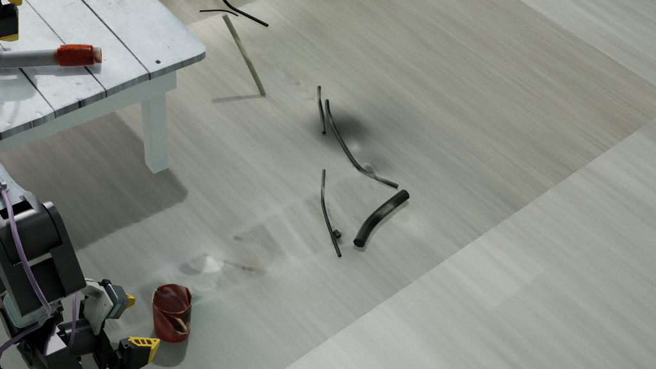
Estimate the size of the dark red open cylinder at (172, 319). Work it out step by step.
Actual size: about 10.4 cm
Edge pixels: (172, 283), (172, 342)
Size in pixels = 342 - 283 = 59 px
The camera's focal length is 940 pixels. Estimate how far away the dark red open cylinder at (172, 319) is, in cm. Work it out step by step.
Distance from the camera = focal length * actual size / size in pixels = 940 * 10.4 / 59 = 165.7 cm
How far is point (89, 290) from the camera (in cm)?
145.5
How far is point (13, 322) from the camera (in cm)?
137.3
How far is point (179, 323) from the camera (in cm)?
158.5
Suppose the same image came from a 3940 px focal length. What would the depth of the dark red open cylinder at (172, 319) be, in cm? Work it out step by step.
Distance from the camera = focal length * actual size / size in pixels = 3940 * 10.4 / 59 = 694.5 cm
